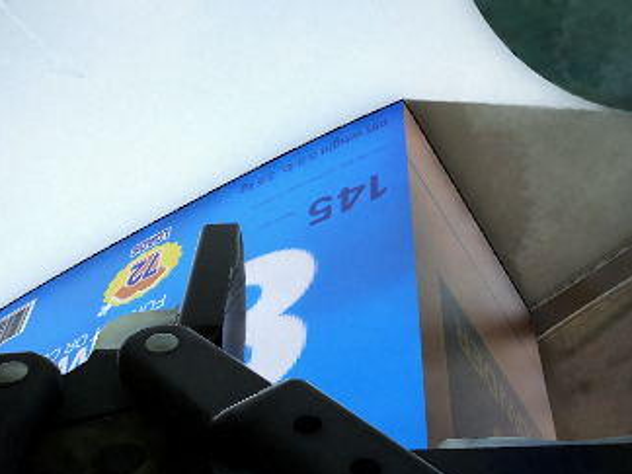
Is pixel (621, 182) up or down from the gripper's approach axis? down
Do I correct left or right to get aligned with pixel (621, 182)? right
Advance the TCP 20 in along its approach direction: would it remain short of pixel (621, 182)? nope
